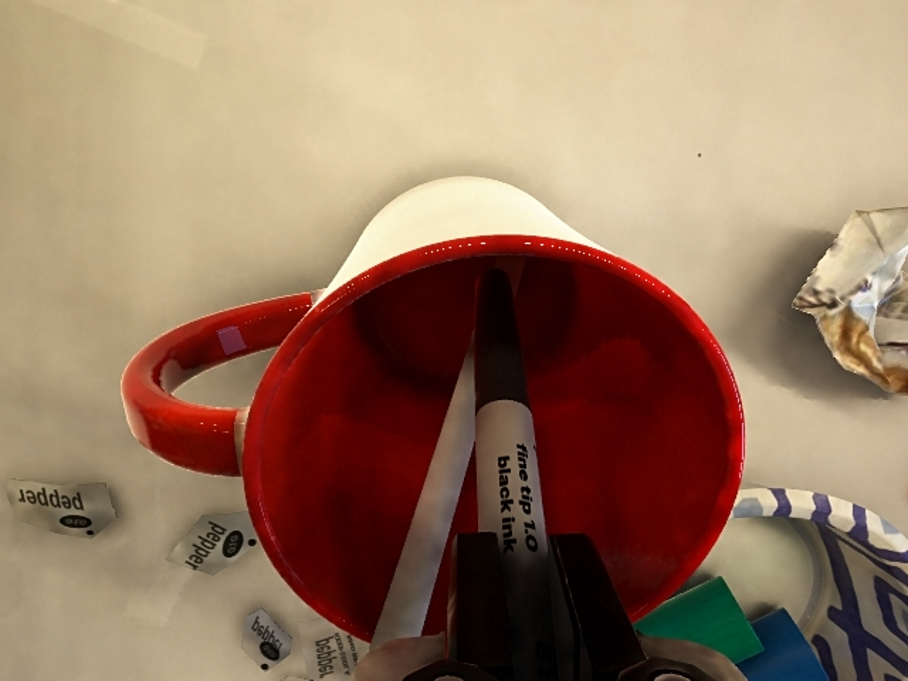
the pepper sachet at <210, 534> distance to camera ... 252 millimetres
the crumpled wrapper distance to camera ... 194 millimetres
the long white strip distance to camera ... 138 millimetres
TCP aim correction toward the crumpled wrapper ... right by 105 millimetres and up by 40 millimetres
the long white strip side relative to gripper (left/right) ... left
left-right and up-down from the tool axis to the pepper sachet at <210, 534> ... left by 102 millimetres and down by 50 millimetres
